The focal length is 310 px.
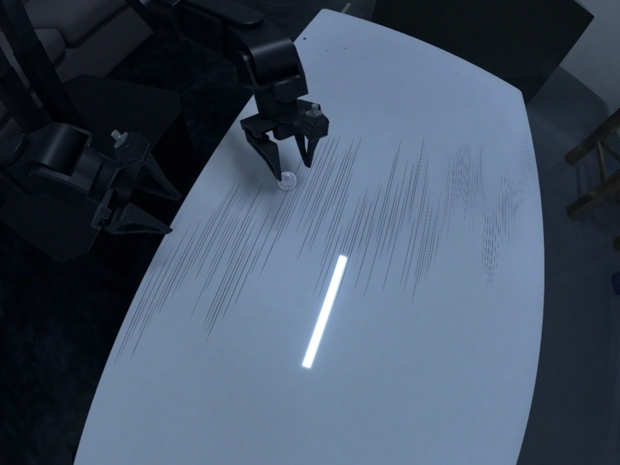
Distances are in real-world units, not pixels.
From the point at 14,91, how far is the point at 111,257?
0.513 m

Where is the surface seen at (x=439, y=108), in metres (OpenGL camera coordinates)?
(0.304, 0.293, -0.653)

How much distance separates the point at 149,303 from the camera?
407 mm

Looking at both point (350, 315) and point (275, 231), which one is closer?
point (350, 315)

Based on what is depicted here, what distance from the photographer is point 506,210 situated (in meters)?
0.559

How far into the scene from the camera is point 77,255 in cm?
61.2

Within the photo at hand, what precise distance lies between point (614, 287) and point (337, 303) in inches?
65.82

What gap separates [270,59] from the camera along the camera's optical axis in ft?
1.118

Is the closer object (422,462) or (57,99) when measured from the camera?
(422,462)

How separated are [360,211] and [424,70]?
1.622ft

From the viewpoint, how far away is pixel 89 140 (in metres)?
0.292

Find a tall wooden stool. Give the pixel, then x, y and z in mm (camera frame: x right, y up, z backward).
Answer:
(577, 210), at (1301, 107, -1125)

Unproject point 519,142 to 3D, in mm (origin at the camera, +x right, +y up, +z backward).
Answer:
(539, 232, -658)

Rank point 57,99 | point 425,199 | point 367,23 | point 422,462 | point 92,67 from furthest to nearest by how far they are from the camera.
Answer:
point 92,67
point 367,23
point 57,99
point 425,199
point 422,462

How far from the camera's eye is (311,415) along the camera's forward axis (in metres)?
0.375

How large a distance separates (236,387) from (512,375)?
453mm

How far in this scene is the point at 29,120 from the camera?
1.708 feet

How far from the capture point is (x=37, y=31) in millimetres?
708
